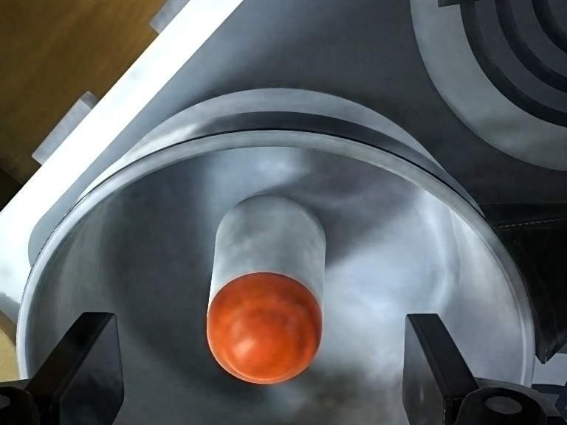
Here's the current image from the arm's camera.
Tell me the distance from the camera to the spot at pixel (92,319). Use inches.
5.2
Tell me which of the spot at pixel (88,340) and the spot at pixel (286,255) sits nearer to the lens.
spot at pixel (88,340)
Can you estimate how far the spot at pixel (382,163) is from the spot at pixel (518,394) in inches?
2.1
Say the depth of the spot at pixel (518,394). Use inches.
3.9
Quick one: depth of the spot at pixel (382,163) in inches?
5.2
